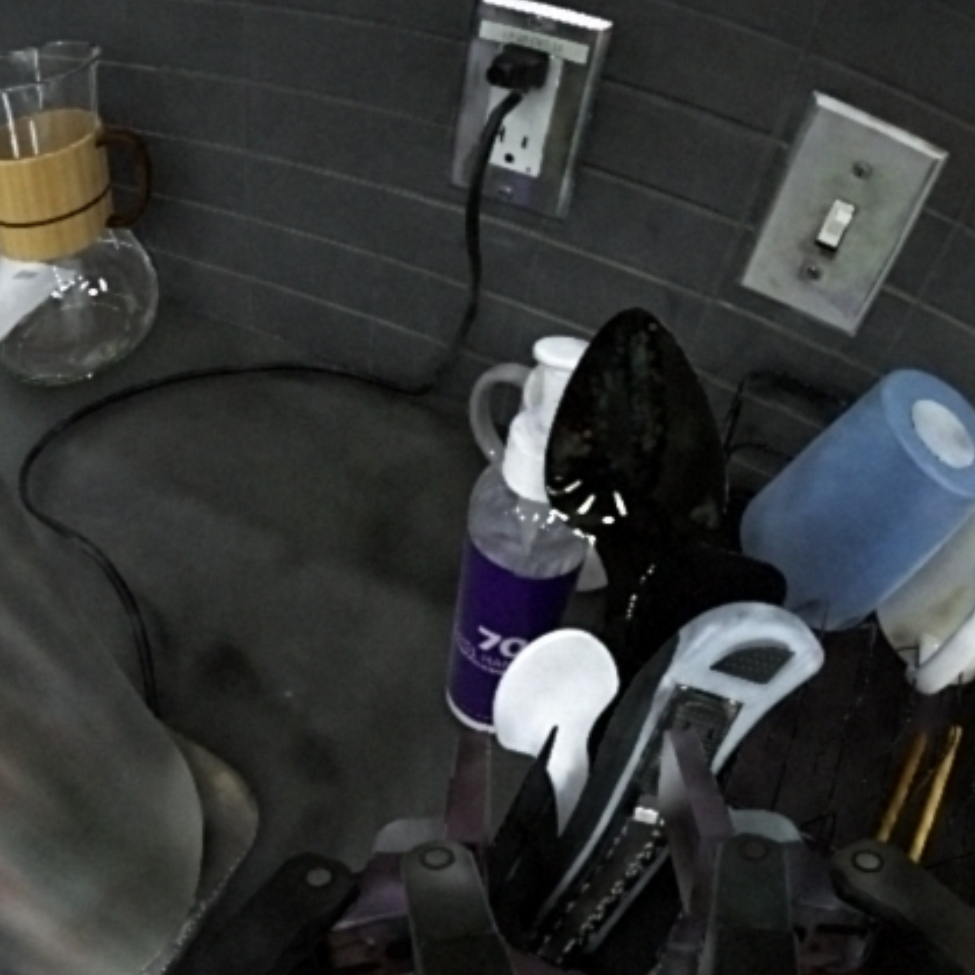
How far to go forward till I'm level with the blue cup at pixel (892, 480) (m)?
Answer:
0.165 m from the fingertips.
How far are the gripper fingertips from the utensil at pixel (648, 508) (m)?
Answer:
It measures 0.105 m.
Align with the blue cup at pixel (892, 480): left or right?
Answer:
Right, I think.
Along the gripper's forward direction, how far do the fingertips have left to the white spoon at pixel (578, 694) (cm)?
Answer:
The white spoon at pixel (578, 694) is 5.8 cm ahead.
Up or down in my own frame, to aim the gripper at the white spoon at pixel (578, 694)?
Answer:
For pointing at the white spoon at pixel (578, 694), the required vertical shift in the gripper's own frame is down.
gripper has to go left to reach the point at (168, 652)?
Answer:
Yes.
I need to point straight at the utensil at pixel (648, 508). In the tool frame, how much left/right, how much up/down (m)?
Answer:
To line the gripper up with the utensil at pixel (648, 508) in its own frame, it should move 0.029 m right and 0.029 m up.
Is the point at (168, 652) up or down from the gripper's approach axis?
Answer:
For pointing at the point at (168, 652), the required vertical shift in the gripper's own frame is down.
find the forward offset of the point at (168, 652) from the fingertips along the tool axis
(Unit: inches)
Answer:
Around 7.8 in forward.
